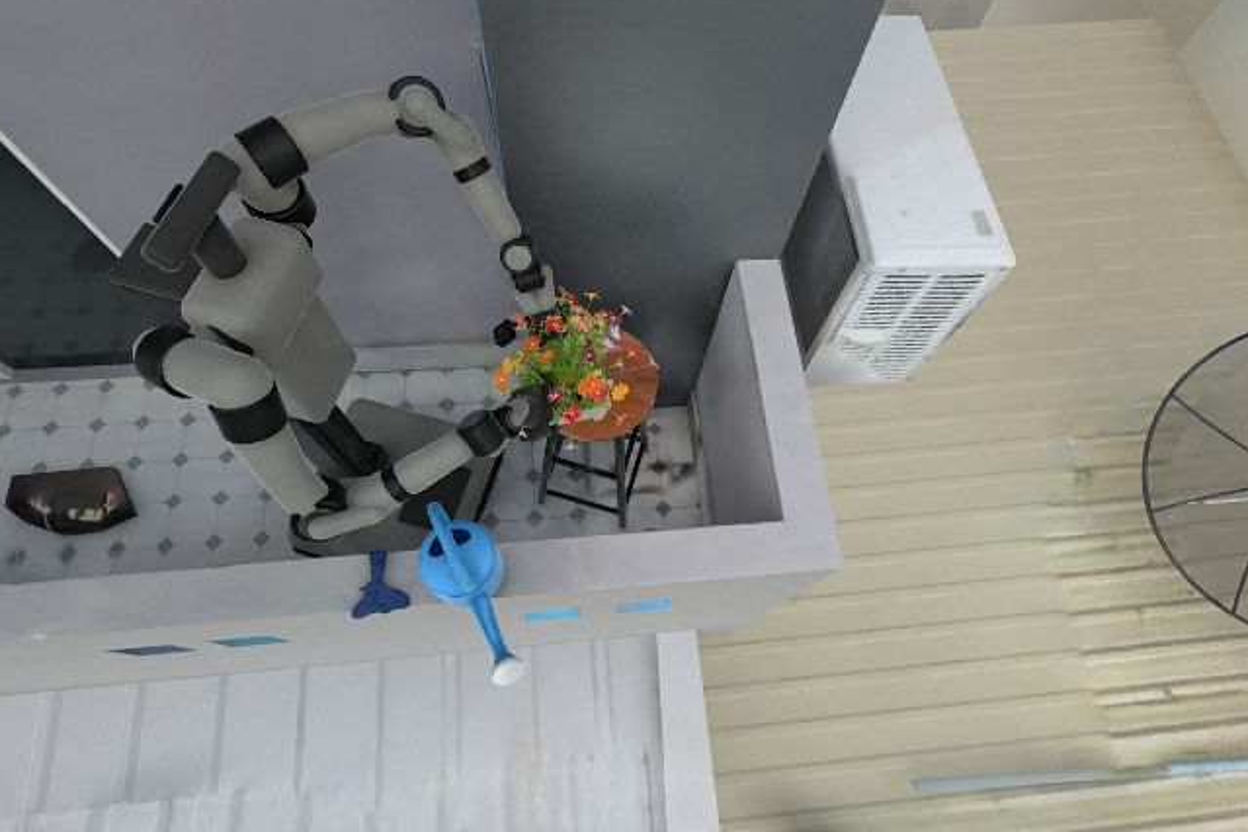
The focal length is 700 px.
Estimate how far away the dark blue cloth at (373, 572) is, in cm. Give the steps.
True size ~ 12.1 cm
Opposite edges: (369, 548), (382, 613)
Apparent size = sqrt((382 - 369)**2 + (613 - 548)**2) = 66 px
Depth = focal length * true size / apparent size = 700 * 12.1 / 66 = 128.3 cm
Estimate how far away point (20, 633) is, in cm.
120.6
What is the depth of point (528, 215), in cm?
141.9
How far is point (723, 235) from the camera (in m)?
1.54
